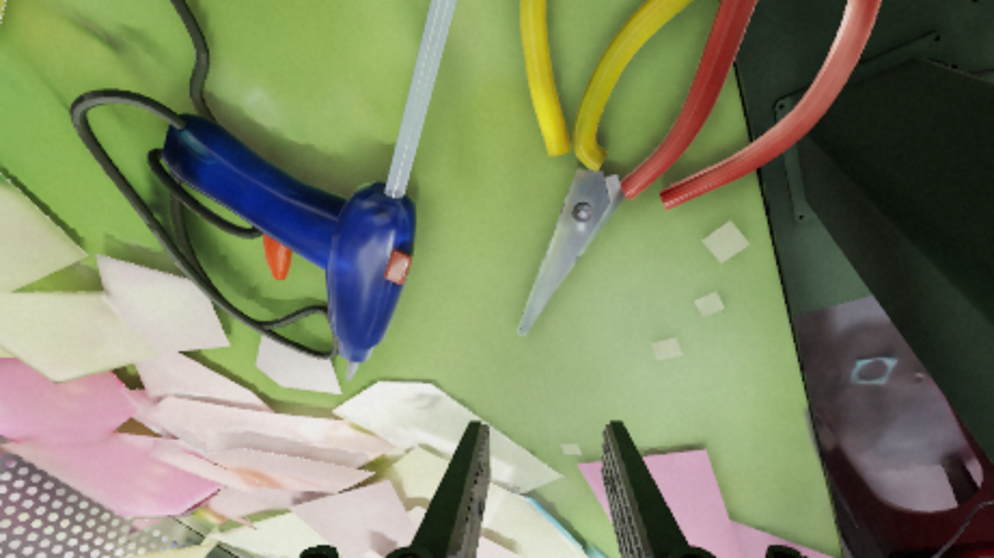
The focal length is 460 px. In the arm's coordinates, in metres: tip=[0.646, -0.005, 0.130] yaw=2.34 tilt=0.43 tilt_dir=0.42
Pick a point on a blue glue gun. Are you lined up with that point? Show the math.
Blue glue gun: at (367, 250)
Going straight down, the gripper lands at: (570, 312)
Offset right in the picture ≈ -0.089 m
Offset up in the picture ≈ 0.045 m
Picture right, in the arm's axes = (cos(yaw), sin(yaw)) = (cos(2.34), sin(2.34)) = (-0.696, 0.718)
Picture up, in the arm's axes = (-sin(yaw), cos(yaw)) = (-0.718, -0.696)
Move = offset right × picture right + offset up × picture up = -0.089 × (-0.696, 0.718) + 0.045 × (-0.718, -0.696) = (0.030, -0.095) m
New position = tip + move = (0.646, -0.005) + (0.030, -0.095) = (0.676, -0.100) m
Distance to move = √(0.030² + (-0.095)²) = 0.100 m
Lined up (within 0.02 m)? 0.100 ≥ 0.02, so no
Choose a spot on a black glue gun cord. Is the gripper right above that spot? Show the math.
Black glue gun cord: at (264, 328)
Going straight down, the gripper lands at: (570, 312)
Offset right in the picture ≈ -0.176 m
Offset up in the picture ≈ -0.021 m
Picture right, in the arm's axes = (cos(yaw), sin(yaw)) = (cos(2.34), sin(2.34)) = (-0.696, 0.718)
Picture up, in the arm's axes = (-sin(yaw), cos(yaw)) = (-0.718, -0.696)
Move = offset right × picture right + offset up × picture up = -0.176 × (-0.696, 0.718) + (-0.021) × (-0.718, -0.696) = (0.138, -0.112) m
New position = tip + move = (0.646, -0.005) + (0.138, -0.112) = (0.784, -0.117) m
Distance to move = √(0.138² + (-0.112)²) = 0.178 m
Lined up (within 0.02 m)? 0.178 ≥ 0.02, so no
